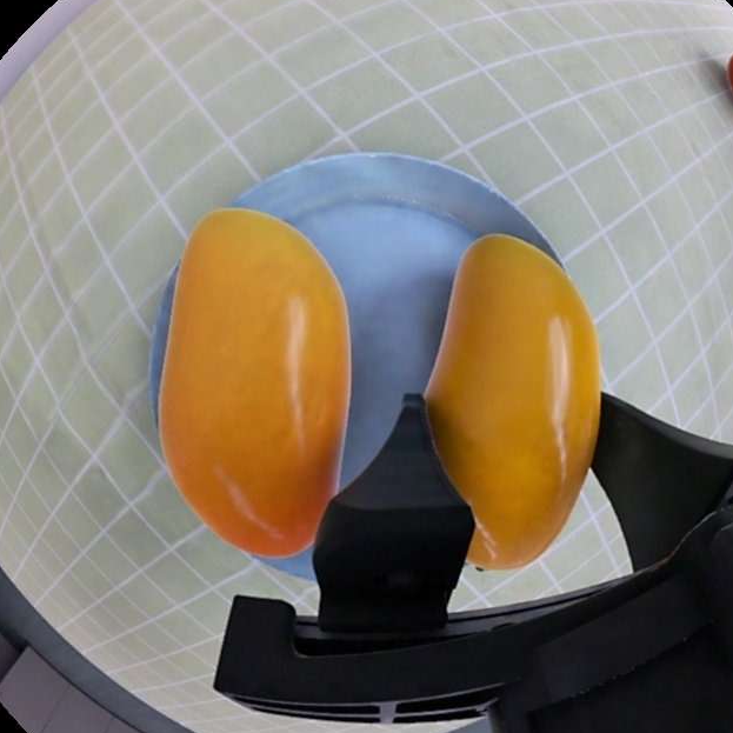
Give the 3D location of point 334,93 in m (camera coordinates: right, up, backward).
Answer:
(-0.020, 0.145, -0.146)

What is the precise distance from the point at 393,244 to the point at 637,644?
141mm

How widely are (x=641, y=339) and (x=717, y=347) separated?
96 millimetres

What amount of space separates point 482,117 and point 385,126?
0.176 ft

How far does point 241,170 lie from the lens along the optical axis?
0.152m

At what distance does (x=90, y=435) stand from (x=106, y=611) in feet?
0.608

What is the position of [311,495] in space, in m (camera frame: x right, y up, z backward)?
(-0.017, -0.038, -0.097)

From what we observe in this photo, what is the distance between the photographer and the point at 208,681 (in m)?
0.210

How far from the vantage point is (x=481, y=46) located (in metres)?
0.139

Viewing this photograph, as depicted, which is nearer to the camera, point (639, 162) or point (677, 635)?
point (677, 635)

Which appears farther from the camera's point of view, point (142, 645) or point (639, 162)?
point (142, 645)

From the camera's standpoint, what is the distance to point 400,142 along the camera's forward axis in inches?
5.92

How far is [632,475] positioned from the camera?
83 millimetres

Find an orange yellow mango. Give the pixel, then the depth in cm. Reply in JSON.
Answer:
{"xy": [278, 350], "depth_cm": 8.7}

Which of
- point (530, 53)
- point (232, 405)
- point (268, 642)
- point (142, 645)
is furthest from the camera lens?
point (142, 645)

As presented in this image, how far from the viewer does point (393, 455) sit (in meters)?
0.072

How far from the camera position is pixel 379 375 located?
14.3 cm

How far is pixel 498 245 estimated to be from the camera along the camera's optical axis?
0.327ft
